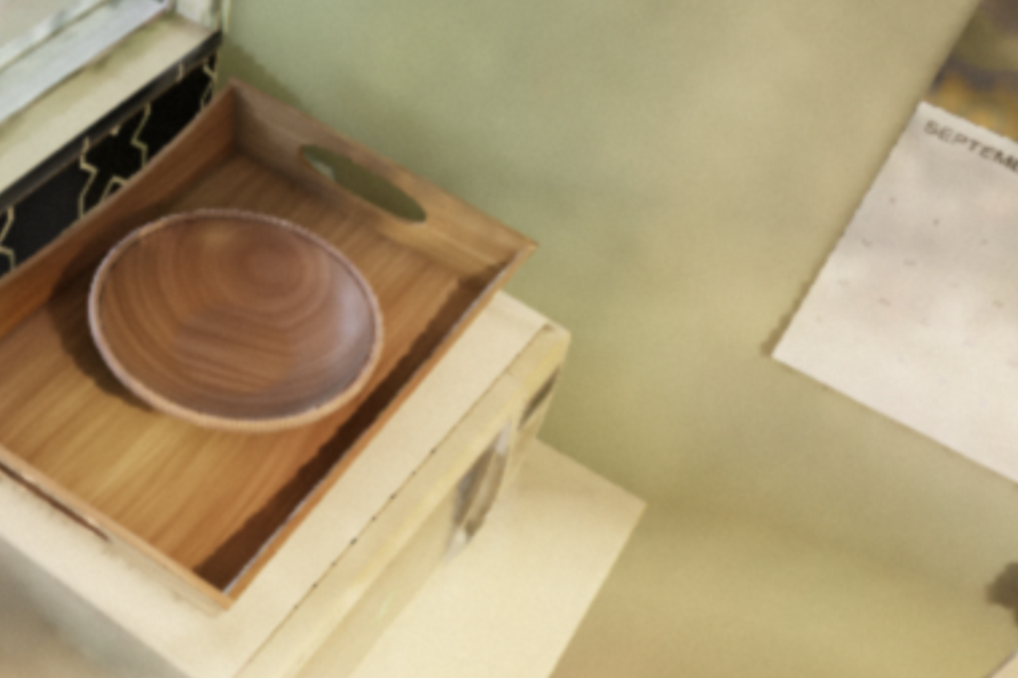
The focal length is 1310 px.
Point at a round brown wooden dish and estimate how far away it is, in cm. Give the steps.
Pixel: (296, 347)
Endpoints: (88, 320), (382, 320)
Span in the image = 382 − 88 = 294 px
Physical span ≈ 25.2 cm
Distance from the camera = focal length × physical span / span in the image = 1310 × 25.2 / 294 = 112.3 cm
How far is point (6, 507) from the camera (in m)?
1.033
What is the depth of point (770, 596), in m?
1.508
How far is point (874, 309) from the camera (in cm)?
119.0
